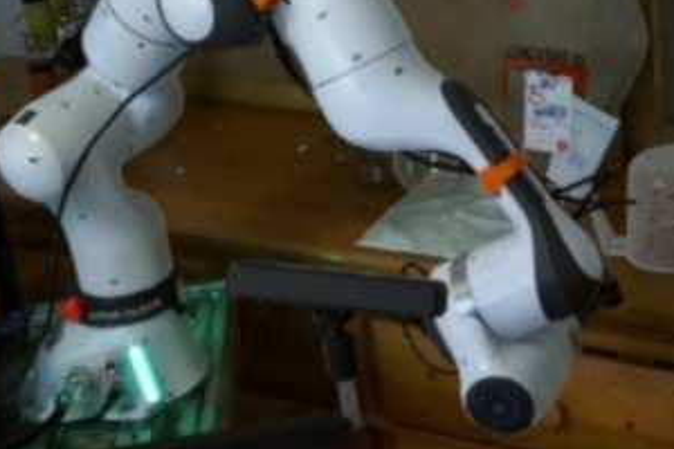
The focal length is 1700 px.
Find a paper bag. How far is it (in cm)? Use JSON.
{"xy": [609, 37], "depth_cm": 222.4}
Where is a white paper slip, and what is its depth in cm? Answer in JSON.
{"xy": [594, 131], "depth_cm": 223.7}
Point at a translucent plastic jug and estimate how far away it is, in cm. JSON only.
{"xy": [654, 241], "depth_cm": 202.4}
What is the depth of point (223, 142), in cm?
258.4
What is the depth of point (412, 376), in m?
2.238
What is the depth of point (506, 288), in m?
1.630
